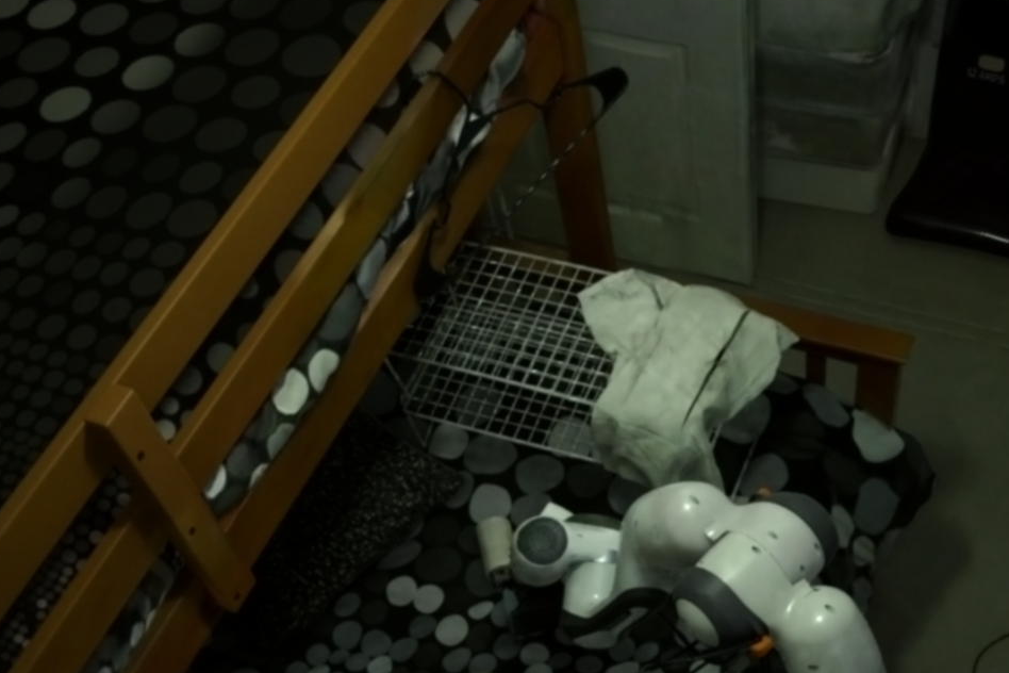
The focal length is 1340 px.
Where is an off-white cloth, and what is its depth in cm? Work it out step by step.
Position in the image: (645, 375)
Opposite edges: (613, 472), (703, 285)
Span in the image = √((703 - 613)² + (472 - 285)²) = 208 px
Real span ≈ 34.5 cm
Distance = focal length × real span / span in the image = 1340 × 34.5 / 208 = 222.3 cm
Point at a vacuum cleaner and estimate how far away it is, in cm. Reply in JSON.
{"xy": [927, 218], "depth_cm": 365.0}
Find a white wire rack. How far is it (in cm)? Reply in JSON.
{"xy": [560, 452], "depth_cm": 230.3}
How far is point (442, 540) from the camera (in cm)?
240.1
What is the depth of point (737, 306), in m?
2.155
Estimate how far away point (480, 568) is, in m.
2.378
